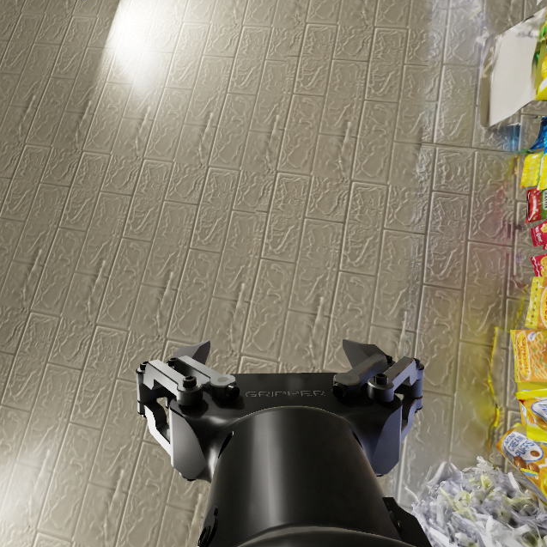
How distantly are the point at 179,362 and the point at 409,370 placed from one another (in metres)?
0.110

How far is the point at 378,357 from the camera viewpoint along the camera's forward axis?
14.2 cm

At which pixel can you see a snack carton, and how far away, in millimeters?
(519, 51), 590 millimeters

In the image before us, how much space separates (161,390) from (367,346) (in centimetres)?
12.4

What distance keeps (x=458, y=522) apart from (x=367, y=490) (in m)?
0.557

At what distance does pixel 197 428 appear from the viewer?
10.1 cm

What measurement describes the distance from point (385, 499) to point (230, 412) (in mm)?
58

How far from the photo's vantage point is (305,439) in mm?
73

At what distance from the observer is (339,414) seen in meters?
0.105

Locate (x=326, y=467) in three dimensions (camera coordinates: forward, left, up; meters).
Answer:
(0.064, -0.012, -0.044)

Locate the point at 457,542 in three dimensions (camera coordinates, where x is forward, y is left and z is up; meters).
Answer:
(0.426, -0.274, -0.400)

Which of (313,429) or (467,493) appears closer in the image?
(313,429)

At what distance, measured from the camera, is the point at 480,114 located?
25.23 inches

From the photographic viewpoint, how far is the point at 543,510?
15.14 inches

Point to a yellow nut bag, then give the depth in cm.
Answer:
(530, 165), 61.2 cm

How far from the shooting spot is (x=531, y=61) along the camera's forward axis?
562 millimetres

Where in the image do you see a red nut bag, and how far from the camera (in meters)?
(538, 200), 0.584 meters

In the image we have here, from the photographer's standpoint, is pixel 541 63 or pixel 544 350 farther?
pixel 541 63

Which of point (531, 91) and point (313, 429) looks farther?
point (531, 91)

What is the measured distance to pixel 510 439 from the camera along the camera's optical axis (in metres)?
0.495
